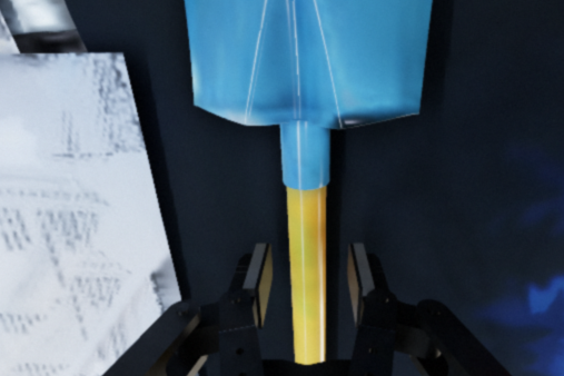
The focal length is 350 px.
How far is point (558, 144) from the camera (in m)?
0.17
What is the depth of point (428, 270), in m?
0.21
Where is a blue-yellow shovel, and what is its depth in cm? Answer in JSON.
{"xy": [293, 5], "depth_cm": 12.5}
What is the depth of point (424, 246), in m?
0.20
